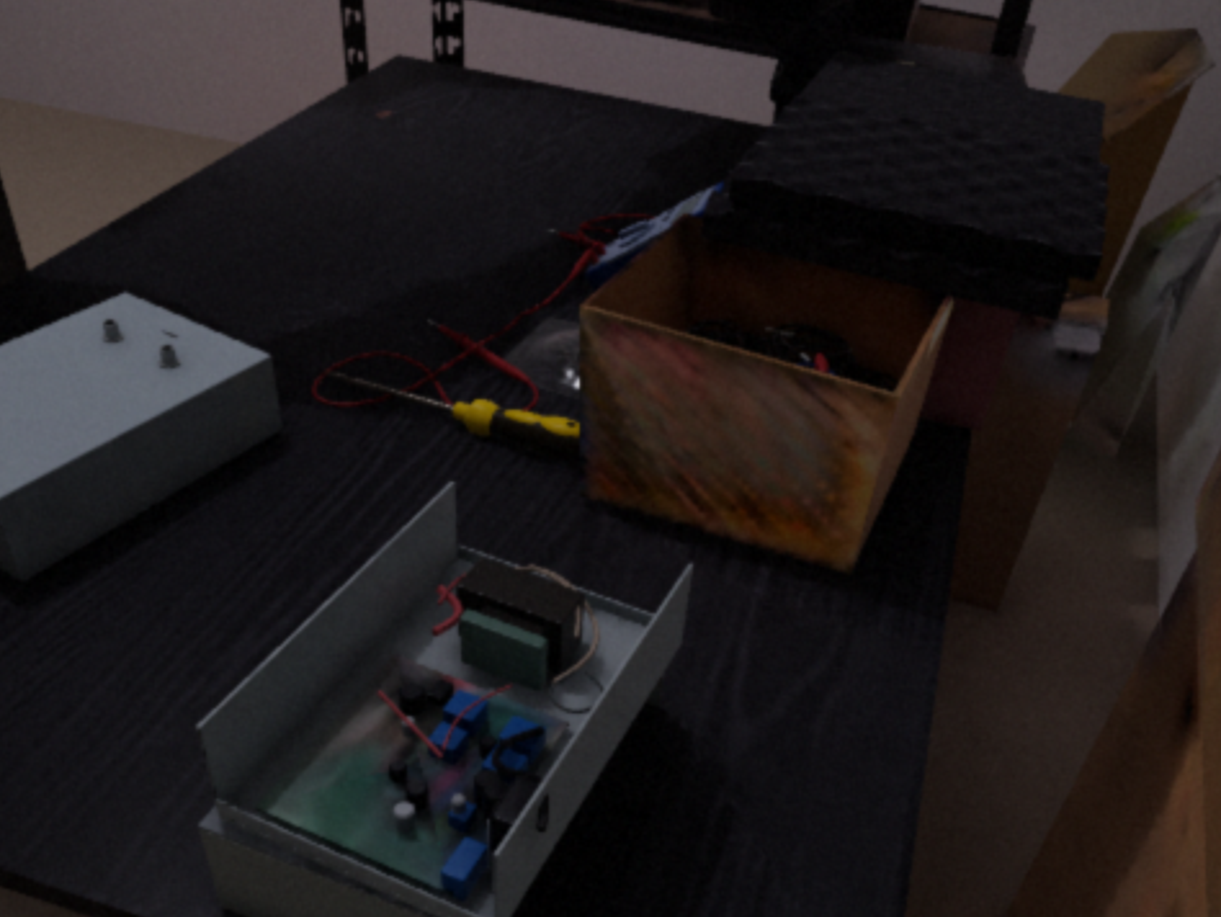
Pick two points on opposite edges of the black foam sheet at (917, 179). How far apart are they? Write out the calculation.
True size ≈ 25.2 cm
Edges: (755, 143), (1104, 222)
Size in pixels = √((1104 − 755)² + (222 − 143)²) = 358 px
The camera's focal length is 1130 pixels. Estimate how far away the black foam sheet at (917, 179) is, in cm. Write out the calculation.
Depth = focal length × true size / size in pixels = 1130 × 25.2 / 358 = 79.5 cm
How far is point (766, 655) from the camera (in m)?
0.680
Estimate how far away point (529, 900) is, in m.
0.537
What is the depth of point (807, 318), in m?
0.845
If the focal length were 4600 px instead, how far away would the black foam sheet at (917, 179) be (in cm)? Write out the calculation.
Depth = focal length × true size / size in pixels = 4600 × 25.2 / 358 = 323.8 cm
